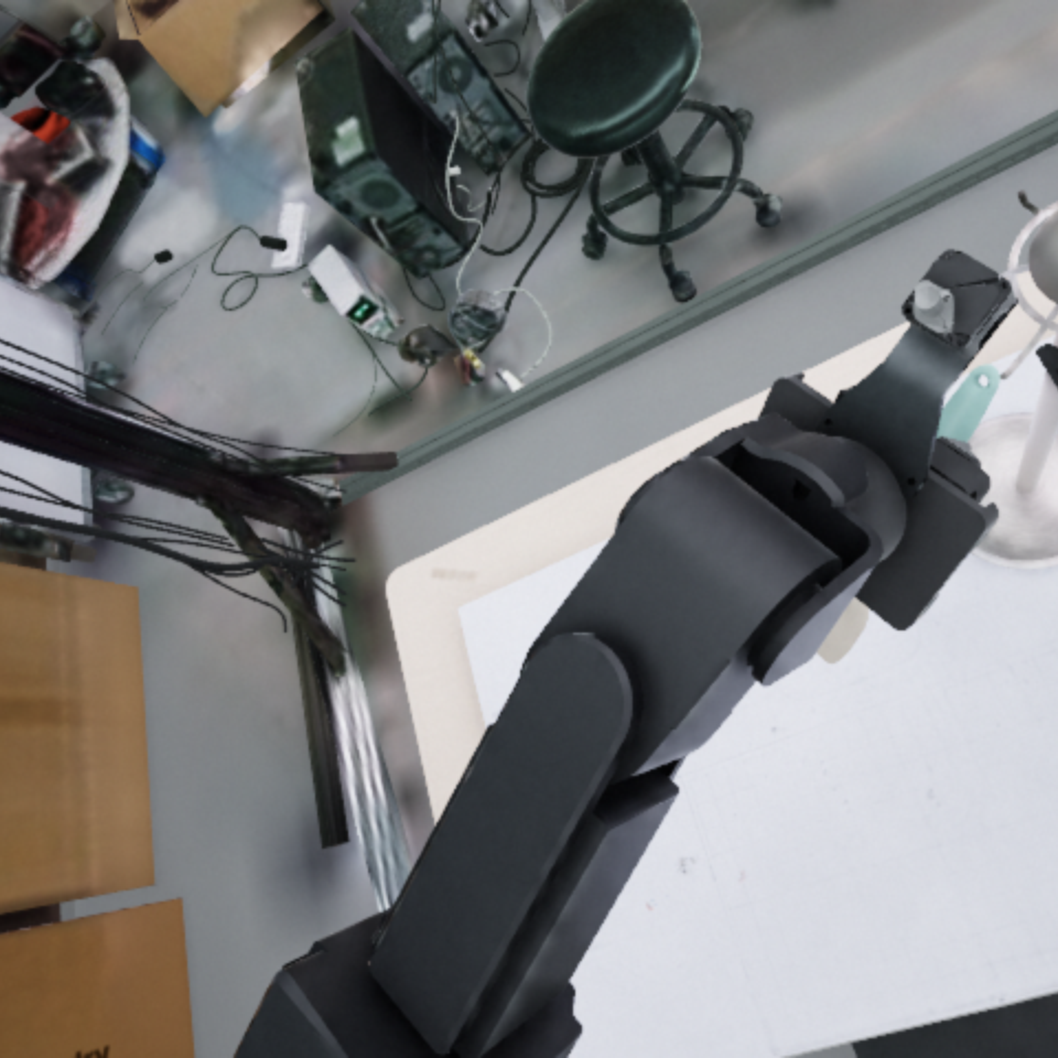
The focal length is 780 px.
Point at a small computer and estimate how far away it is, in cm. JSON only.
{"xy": [406, 45], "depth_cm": 164.0}
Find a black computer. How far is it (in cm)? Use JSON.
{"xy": [364, 106], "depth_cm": 160.9}
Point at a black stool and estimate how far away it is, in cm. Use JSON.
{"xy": [587, 71], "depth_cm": 129.3}
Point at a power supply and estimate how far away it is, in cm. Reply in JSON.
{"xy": [360, 287], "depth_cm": 179.3}
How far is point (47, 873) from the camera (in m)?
1.605
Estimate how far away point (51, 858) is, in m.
1.624
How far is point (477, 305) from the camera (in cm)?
164.7
